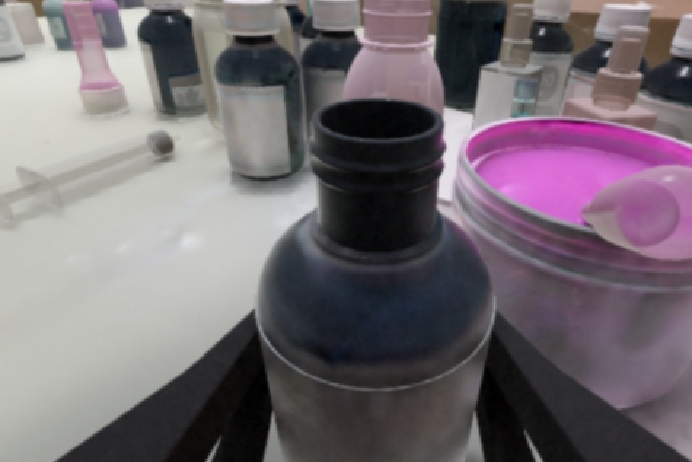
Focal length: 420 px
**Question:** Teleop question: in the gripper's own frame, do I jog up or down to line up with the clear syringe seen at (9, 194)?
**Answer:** Down

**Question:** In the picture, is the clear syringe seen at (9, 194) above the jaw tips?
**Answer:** Yes

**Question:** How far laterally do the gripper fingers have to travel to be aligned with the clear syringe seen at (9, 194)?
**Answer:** Left 7.3 in

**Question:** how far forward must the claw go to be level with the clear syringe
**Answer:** 4.3 in

